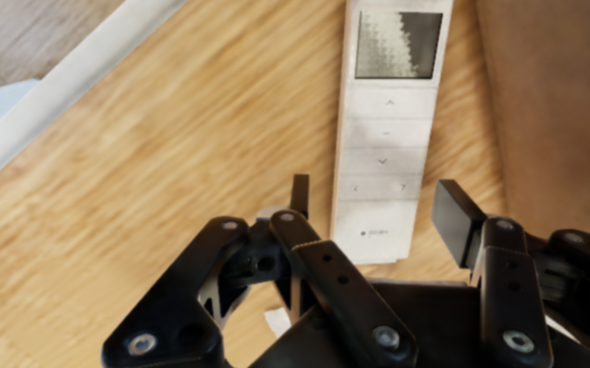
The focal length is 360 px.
> In three-dimensional space, how far apart are the surface at (266, 184) and the white remote control at pixel (393, 161)? I need it in inches. Leave out the unit.
2.5
> In three-dimensional space, how far apart are the surface at (248, 106) and the surface at (263, 285)? I need it in inches. Leave out the unit.
4.2
> In three-dimensional space, how far apart are the surface at (527, 196) and the surface at (327, 35)? I need it in inches. Leave out the unit.
5.0
> In three-dimensional space, how far apart are the surface at (252, 158) and the surface at (432, 314)? I need it in inches. Leave out the unit.
4.6
> What's the distance from my viewpoint to the surface at (432, 314)? I need it in inches. Leave out the unit.
3.4
> How far away does the surface at (263, 285) sit from the point where this was shot? I need it in inches. Leave out the unit.
8.5
> Along the viewing direction, how far away is the white remote control at pixel (393, 161)? I need it in inches. Leave out the unit.
6.8
> Please tell me the depth of the surface at (327, 35) as seen from the camera. I need it in inches. Leave out the unit.
6.4
